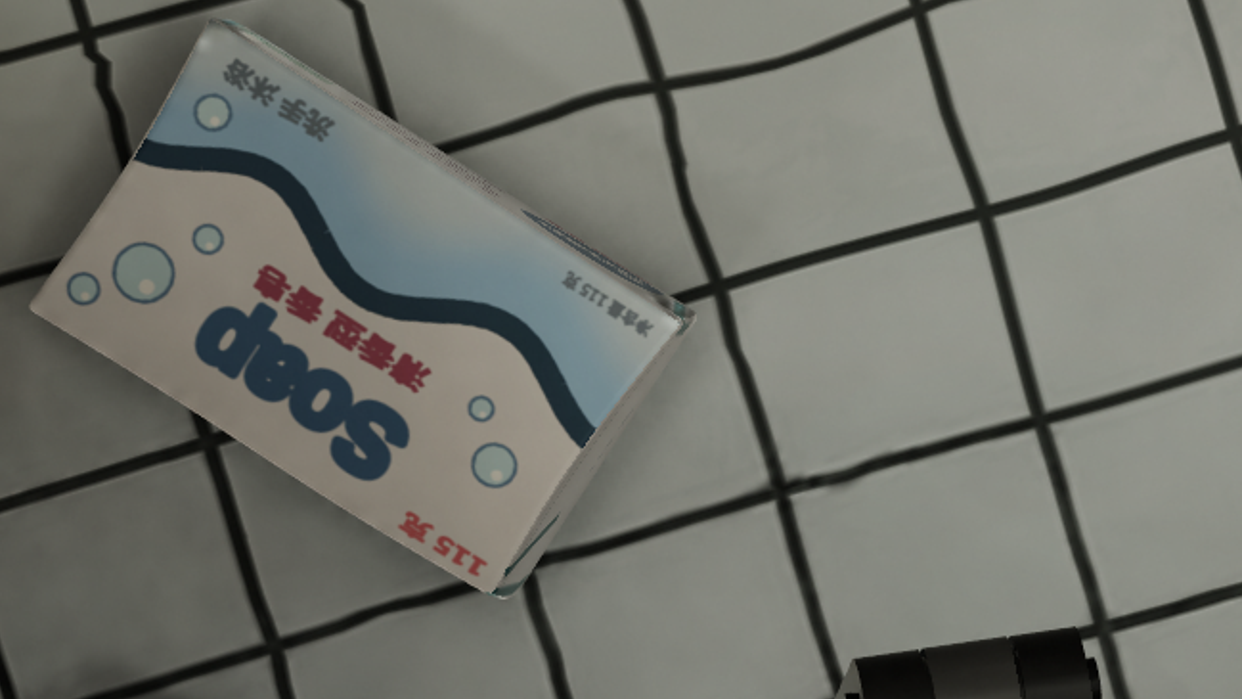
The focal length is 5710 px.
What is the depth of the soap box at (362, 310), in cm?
98.7
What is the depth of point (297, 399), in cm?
98.6
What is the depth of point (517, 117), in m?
1.018
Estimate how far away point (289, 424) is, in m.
0.986
